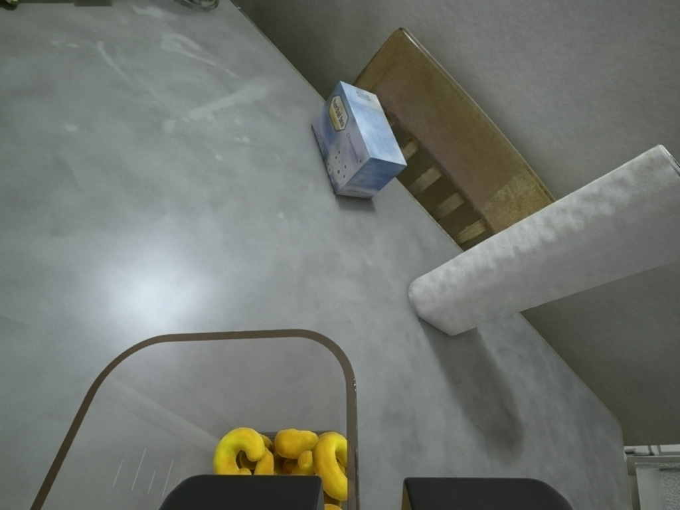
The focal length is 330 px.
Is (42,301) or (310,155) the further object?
(310,155)

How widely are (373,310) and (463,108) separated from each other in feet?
1.184

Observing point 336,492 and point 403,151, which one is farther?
point 403,151

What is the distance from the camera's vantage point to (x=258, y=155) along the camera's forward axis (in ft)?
1.339

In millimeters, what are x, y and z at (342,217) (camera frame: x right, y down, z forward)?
(3, -50, 443)

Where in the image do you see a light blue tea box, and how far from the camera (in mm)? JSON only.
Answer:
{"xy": [352, 164], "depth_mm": 424}

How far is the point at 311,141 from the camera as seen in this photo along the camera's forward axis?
1.575ft

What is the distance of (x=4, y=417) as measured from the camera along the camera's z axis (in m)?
0.196

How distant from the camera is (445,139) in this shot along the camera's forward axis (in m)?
0.558

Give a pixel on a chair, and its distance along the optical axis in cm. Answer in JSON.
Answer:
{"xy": [468, 131], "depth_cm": 54.1}

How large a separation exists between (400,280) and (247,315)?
8.73 inches

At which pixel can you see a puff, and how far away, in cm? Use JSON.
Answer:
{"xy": [229, 455], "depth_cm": 20.3}

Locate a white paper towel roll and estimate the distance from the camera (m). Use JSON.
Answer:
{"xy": [628, 233], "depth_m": 0.274}

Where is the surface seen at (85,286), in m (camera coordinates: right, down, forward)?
(-0.188, 0.023, 0.247)

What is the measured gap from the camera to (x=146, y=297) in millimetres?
267

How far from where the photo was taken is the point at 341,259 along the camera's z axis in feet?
1.334

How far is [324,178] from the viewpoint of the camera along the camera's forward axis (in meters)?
0.459

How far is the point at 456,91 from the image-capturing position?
52.2 cm

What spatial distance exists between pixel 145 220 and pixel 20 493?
0.196m

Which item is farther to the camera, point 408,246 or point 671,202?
point 408,246

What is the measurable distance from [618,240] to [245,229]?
0.340m
